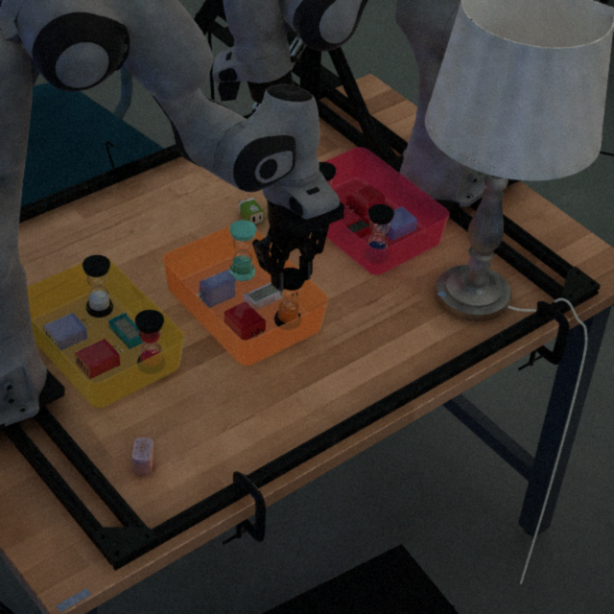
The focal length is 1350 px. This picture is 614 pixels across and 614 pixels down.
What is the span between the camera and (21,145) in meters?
1.767

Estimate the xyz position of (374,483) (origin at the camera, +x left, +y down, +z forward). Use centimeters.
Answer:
(-15.2, 39.6, 302.7)

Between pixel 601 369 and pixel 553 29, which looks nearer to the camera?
pixel 553 29

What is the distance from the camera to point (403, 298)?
92.24 inches

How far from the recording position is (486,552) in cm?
290.7

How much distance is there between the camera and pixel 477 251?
2.276 meters

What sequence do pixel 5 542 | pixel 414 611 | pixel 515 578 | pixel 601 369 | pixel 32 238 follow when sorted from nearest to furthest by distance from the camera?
pixel 5 542 < pixel 414 611 < pixel 32 238 < pixel 515 578 < pixel 601 369

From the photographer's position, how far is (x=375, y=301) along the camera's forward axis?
2334 millimetres

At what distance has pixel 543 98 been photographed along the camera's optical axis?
194.3cm

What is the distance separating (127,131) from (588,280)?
119.5 centimetres

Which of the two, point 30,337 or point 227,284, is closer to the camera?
point 30,337

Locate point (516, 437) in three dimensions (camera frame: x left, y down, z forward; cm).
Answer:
(-49.1, 30.7, 315.2)

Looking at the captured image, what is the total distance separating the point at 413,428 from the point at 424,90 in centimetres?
102.0

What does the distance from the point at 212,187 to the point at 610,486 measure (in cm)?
119.5

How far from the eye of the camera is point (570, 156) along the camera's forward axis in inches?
79.33

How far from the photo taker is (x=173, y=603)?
2761 mm

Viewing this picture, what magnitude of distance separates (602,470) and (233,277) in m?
1.217

